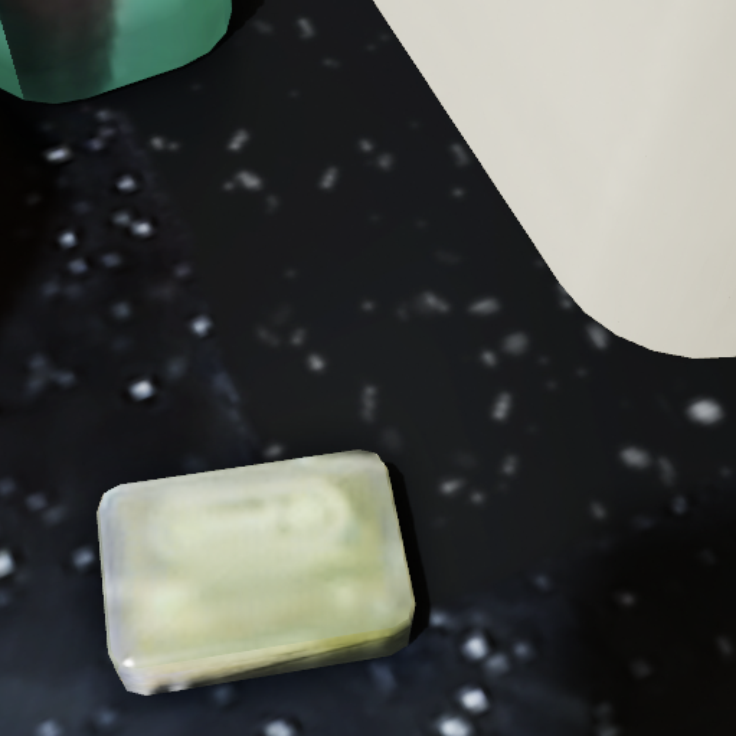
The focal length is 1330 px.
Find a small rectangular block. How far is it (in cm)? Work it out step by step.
Position in the image: (324, 597)
Opposite edges: (103, 594), (403, 547)
Apparent size = sqrt((403 - 103)**2 + (594 - 547)**2) = 304 px
Physical size ~ 3.4 cm
Distance from the camera = focal length * physical size / apparent size = 1330 * 3.4 / 304 = 14.9 cm
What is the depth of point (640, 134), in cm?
12.6
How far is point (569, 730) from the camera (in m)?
0.149
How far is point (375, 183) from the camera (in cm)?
18.8
